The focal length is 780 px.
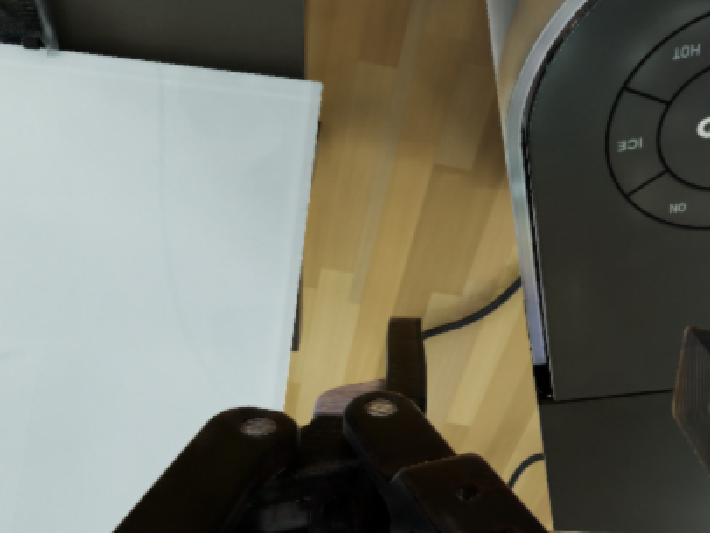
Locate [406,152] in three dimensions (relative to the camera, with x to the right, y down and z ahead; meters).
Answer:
(0.038, -0.083, 0.574)

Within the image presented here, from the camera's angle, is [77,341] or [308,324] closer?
[77,341]

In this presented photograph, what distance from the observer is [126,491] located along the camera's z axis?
28.7 cm

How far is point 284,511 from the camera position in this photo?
117 mm

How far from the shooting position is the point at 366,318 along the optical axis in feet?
2.250

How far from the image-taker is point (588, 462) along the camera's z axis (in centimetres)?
29.7

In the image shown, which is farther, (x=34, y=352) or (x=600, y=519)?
(x=600, y=519)

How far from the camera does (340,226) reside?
62.2 centimetres

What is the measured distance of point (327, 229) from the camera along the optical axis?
62.6 centimetres

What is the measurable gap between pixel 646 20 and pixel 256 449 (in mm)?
141

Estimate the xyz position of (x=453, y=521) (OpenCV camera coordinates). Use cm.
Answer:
(1.1, 2.9, 8.7)

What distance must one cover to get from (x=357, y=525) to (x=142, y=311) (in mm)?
197

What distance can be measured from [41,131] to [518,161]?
0.634 ft

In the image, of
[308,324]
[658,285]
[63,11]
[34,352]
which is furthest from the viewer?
[308,324]

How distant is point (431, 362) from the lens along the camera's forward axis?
716 mm

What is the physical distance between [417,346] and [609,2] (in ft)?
0.324

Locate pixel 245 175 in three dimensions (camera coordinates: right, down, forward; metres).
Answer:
(-0.042, -0.035, 0.308)

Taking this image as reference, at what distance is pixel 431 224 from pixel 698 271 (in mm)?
386

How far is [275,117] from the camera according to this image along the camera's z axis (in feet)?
1.026

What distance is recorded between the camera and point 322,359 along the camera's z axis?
0.723 m

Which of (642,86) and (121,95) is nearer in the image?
(642,86)

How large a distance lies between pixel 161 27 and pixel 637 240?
8.01 inches

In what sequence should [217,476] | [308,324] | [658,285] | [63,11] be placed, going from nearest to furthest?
1. [217,476]
2. [658,285]
3. [63,11]
4. [308,324]
